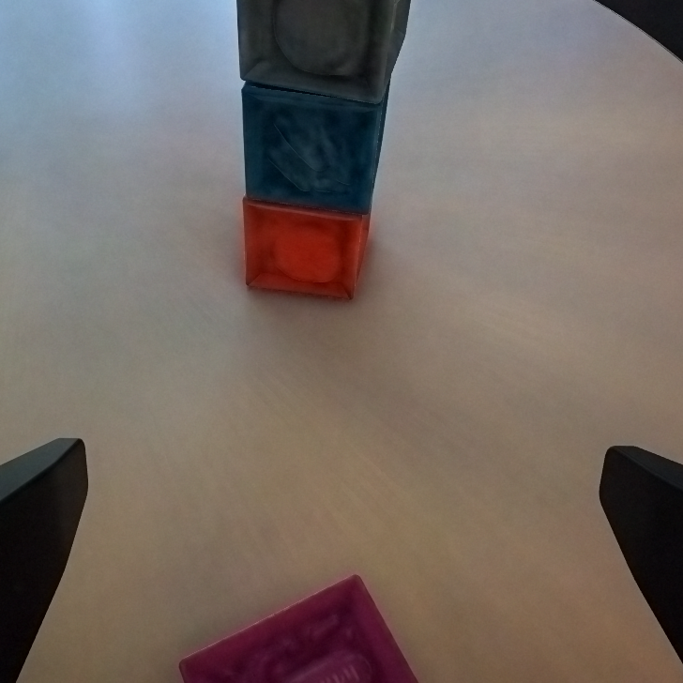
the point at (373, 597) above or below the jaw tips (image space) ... below
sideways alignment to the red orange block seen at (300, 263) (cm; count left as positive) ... +0.3
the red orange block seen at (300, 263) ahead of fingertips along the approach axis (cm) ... 21.3
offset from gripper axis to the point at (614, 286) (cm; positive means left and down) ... (-15.4, +2.8)
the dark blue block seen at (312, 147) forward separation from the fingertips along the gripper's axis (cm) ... 17.7
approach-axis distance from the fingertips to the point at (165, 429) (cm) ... 15.4
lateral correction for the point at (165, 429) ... left
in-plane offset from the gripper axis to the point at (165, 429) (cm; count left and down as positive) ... (+6.1, +7.1)
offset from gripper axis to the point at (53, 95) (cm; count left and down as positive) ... (+17.0, -6.5)
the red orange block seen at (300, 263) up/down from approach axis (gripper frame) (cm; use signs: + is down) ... +1.3
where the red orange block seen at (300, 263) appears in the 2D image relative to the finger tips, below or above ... above
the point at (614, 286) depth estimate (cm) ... 33.6
